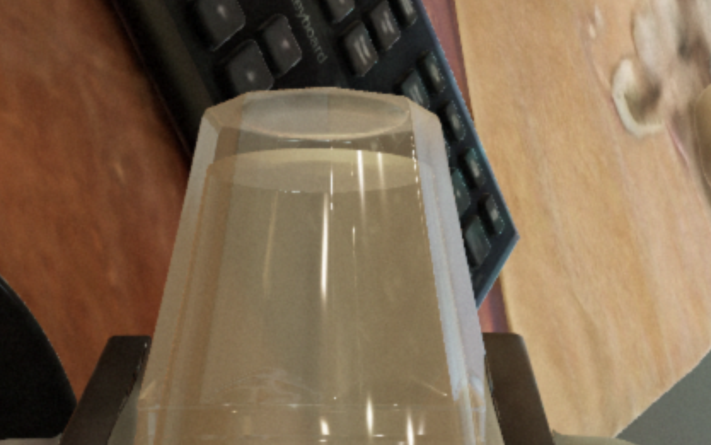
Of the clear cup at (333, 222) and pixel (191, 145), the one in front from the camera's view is the clear cup at (333, 222).
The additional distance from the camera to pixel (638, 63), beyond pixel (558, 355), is 22 cm.
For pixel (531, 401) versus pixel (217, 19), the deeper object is pixel (217, 19).
